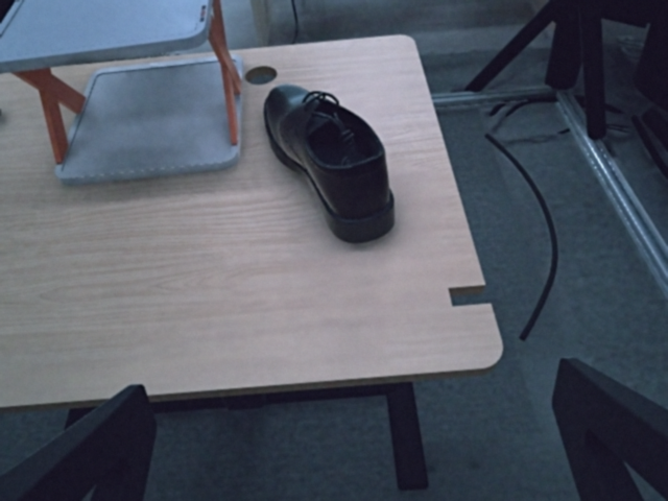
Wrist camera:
For my depth test, please say which of the point at (660, 319) and the black leather shoe at (353, 211) is the farther object.
=> The point at (660, 319).
Which is closer to where the photo was taken from, the point at (358, 333) or the point at (501, 245)?
=> The point at (358, 333).
From where this photo was taken, how far away is the point at (154, 150)? No need to be exact. Spell it out.
=> Sixty-eight centimetres.
